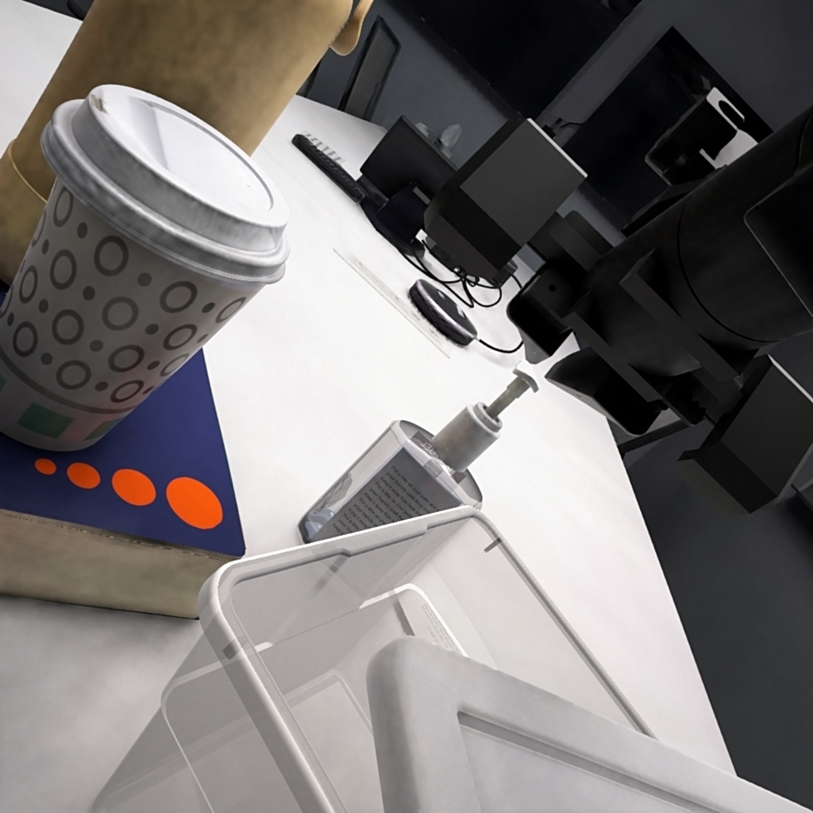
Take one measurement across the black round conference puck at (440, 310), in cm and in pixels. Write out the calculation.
True size ≈ 13.4 cm
Opposite edges: (413, 283), (471, 341)
Apparent size = √((471 - 413)² + (341 - 283)²) = 82 px
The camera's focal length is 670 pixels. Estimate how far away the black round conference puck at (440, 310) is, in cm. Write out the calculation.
Depth = focal length × true size / apparent size = 670 × 13.4 / 82 = 109.5 cm
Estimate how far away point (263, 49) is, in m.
0.285
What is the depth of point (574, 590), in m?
0.692
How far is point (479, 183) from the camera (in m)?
0.256
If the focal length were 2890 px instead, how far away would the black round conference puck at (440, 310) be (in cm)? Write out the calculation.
Depth = focal length × true size / apparent size = 2890 × 13.4 / 82 = 472.3 cm
